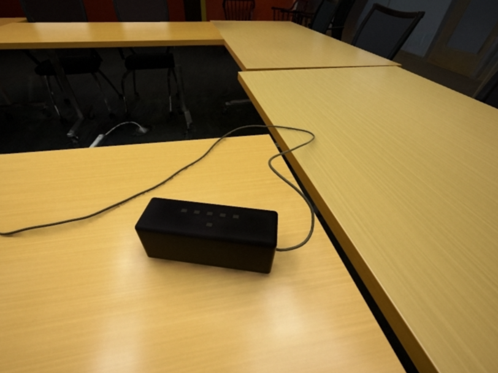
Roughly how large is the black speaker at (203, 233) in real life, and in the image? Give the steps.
Real size ≈ 18.3 cm
Endpoints: (134, 225), (277, 243)
Apparent size = √((277 − 134)² + (243 − 225)²) = 144 px
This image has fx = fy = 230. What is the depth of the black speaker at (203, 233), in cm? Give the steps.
Distance from the camera = focal length × real size / apparent size = 230 × 18.3 / 144 = 29.2 cm
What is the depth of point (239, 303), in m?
0.301
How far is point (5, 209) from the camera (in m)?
0.412
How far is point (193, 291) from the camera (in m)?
0.311
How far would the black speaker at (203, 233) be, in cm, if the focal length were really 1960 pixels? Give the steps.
Distance from the camera = focal length × real size / apparent size = 1960 × 18.3 / 144 = 249.1 cm
